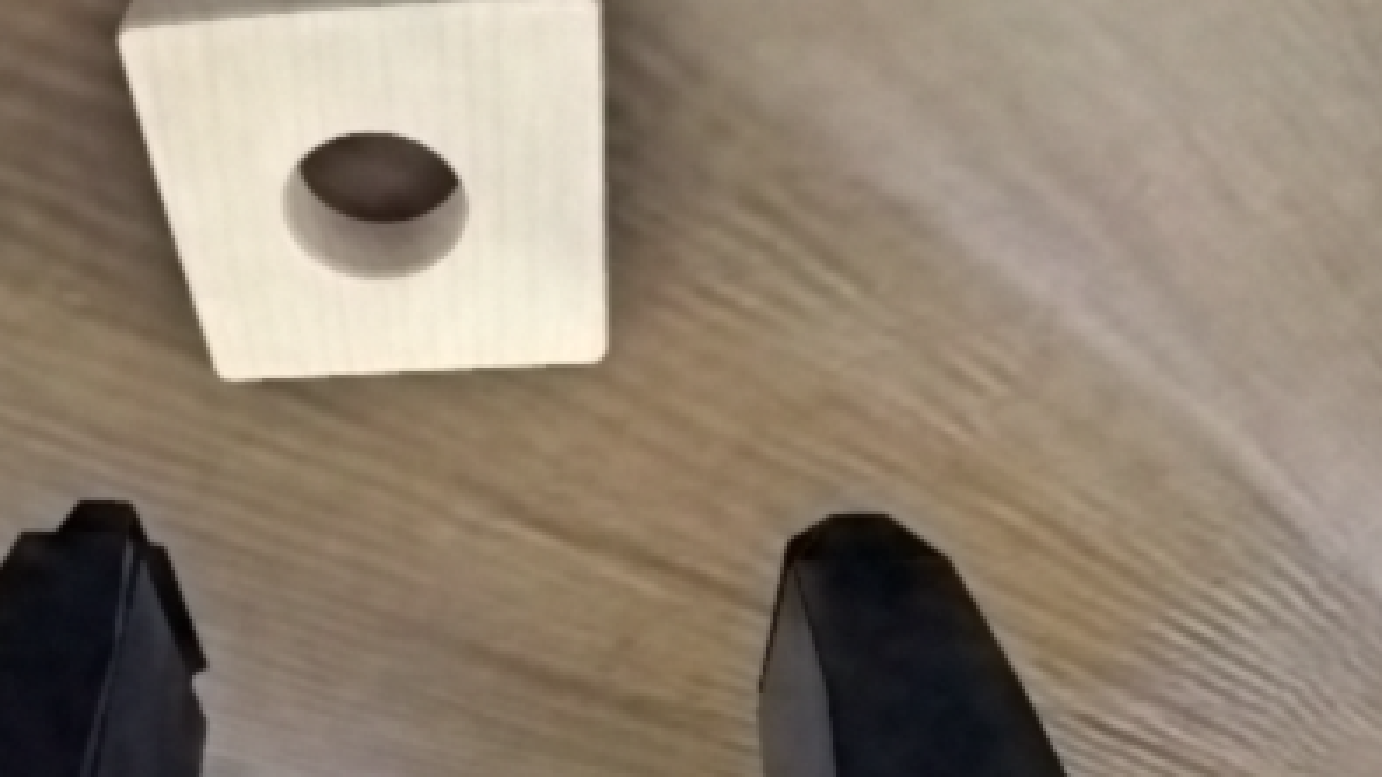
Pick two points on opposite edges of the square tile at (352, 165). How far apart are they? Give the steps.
Actual size ≈ 4.2 cm
Edges: (154, 176), (604, 153)
Apparent size = √((604 - 154)² + (176 - 153)²) = 451 px
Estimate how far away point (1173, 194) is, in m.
0.131
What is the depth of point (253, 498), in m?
0.164
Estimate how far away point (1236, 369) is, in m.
0.152
